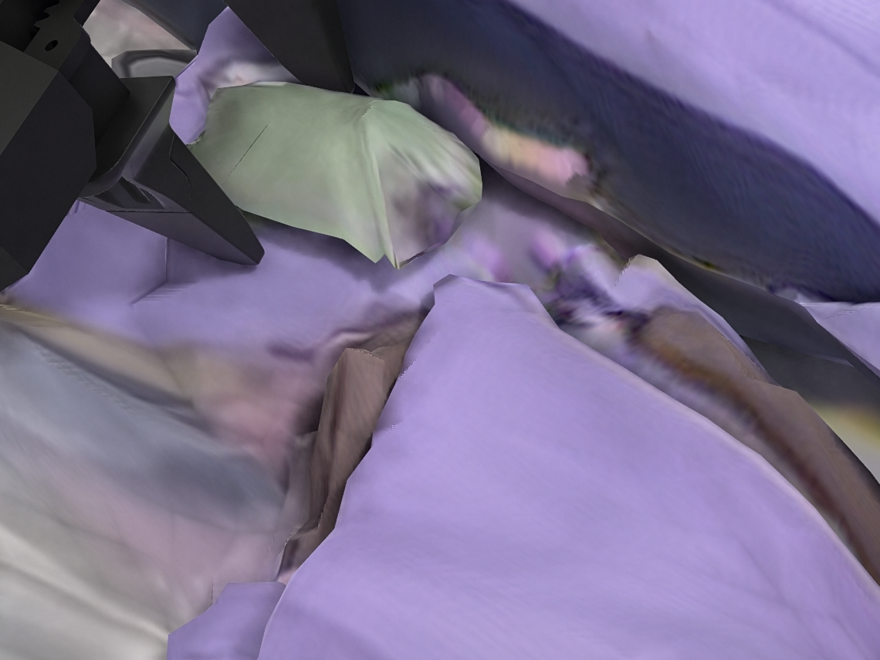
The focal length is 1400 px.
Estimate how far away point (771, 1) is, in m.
0.321
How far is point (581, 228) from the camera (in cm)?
35.9
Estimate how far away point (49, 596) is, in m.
0.331
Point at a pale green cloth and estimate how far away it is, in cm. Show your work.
Location: (387, 201)
Endpoints: (207, 109), (469, 214)
Size in the image = sqrt((469 - 207)^2 + (214 - 109)^2) = 282 px
Actual size: about 7.3 cm
Depth = focal length * actual size / size in the image = 1400 * 7.3 / 282 = 36.2 cm
